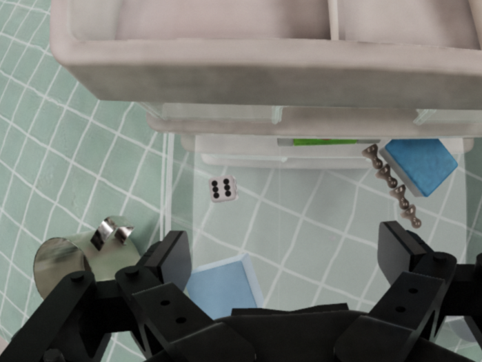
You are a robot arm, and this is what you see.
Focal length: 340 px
### My fingers vs pixel column 420, row 171: how far apart, left to right?
a) left 9 centimetres
b) right 9 centimetres
b

### My fingers vs pixel column 341, row 120: how far apart, left to right?
a) right 3 centimetres
b) left 3 centimetres
a

### What's the z-distance of pixel column 420, row 171 from the camera?
a) 20 centimetres
b) 13 centimetres
a

